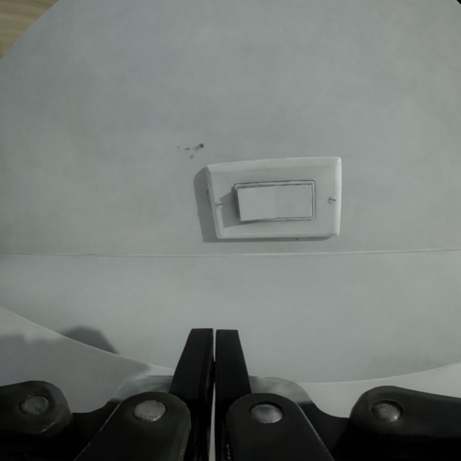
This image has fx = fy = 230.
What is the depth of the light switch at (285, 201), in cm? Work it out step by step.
Physical size ≈ 6.1 cm
Edge pixels: (238, 204), (311, 200)
Size in the image = √((311 − 238)² + (204 − 200)²) = 73 px
Distance = focal length × physical size / size in the image = 230 × 6.1 / 73 = 19.2 cm
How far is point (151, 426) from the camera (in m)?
0.02
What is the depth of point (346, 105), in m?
0.14
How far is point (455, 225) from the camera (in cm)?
15.1
